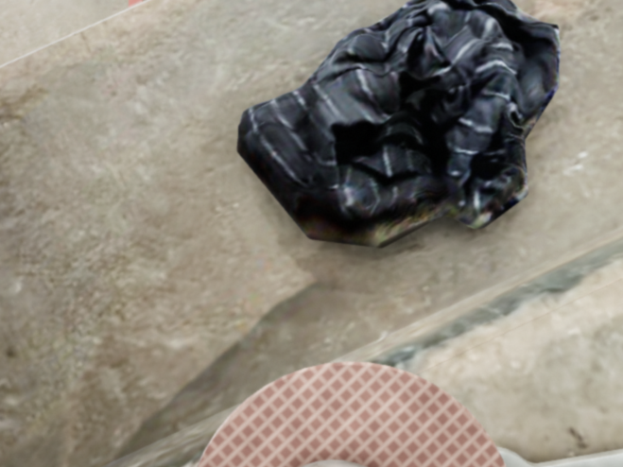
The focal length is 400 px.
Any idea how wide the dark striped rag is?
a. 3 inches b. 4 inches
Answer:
b
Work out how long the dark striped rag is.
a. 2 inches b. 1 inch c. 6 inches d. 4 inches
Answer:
c
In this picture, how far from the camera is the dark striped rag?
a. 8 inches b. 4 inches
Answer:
a
